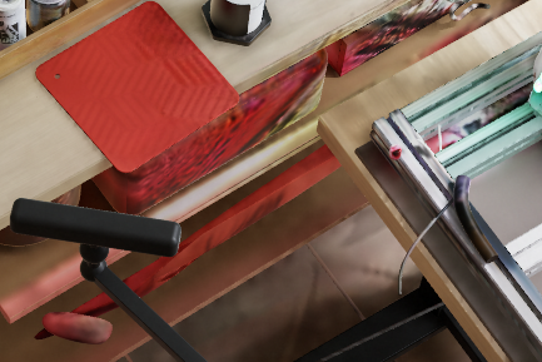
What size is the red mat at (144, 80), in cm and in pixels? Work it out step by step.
Physical span ~ 18.4 cm
Edges: (77, 123), (197, 47)
Span in the image = sqrt((197 - 77)**2 + (123 - 47)**2) = 142 px
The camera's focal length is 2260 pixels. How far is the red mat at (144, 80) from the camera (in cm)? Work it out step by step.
Distance from the camera = focal length * physical span / span in the image = 2260 * 18.4 / 142 = 292.8 cm
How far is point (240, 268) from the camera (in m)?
3.496
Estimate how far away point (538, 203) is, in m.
2.783
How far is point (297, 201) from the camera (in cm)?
356.4
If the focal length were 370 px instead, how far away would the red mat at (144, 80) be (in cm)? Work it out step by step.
Distance from the camera = focal length * physical span / span in the image = 370 * 18.4 / 142 = 47.9 cm
